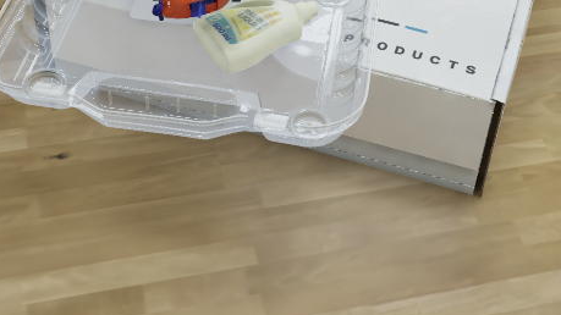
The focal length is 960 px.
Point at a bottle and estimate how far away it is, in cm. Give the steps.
Location: (230, 47)
Edges: (206, 50), (315, 3)
Span in the image = sqrt((315 - 206)^2 + (50 - 3)^2) = 119 px
Actual span: about 9.8 cm
Depth = focal length * actual span / span in the image = 960 * 9.8 / 119 = 79.1 cm
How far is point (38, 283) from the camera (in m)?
0.748
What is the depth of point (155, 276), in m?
0.756
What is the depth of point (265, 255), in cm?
77.3
